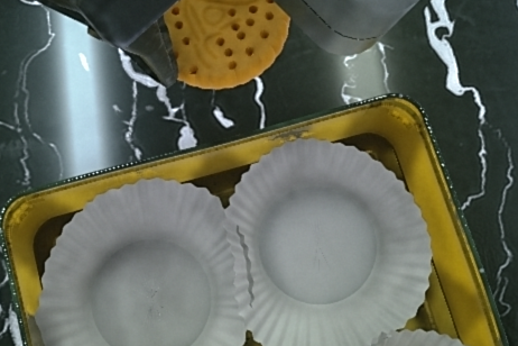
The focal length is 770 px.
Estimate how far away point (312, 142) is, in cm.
33.0
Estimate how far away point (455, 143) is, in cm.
35.5
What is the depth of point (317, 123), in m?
0.314
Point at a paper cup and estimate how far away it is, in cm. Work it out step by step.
Position in the image: (330, 235)
Endpoints: (234, 262), (426, 231)
Size in the image = sqrt((426 - 234)^2 + (262 - 231)^2) = 194 px
Physical size ≈ 8.1 cm
Distance from the camera = focal length * physical size / size in the image = 770 * 8.1 / 194 = 32.1 cm
